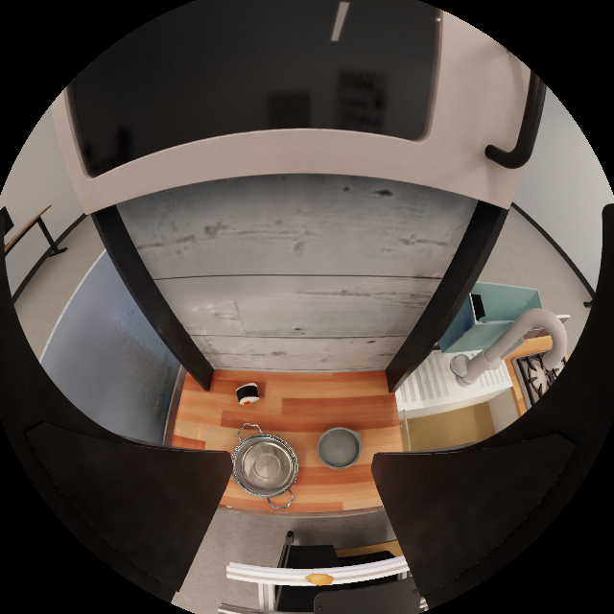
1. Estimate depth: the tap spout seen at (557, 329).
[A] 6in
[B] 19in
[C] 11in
[A] 6in
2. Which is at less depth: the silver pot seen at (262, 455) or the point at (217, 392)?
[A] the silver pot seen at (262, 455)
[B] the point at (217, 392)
[A] the silver pot seen at (262, 455)
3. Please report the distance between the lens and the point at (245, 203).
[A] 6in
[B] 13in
[A] 6in
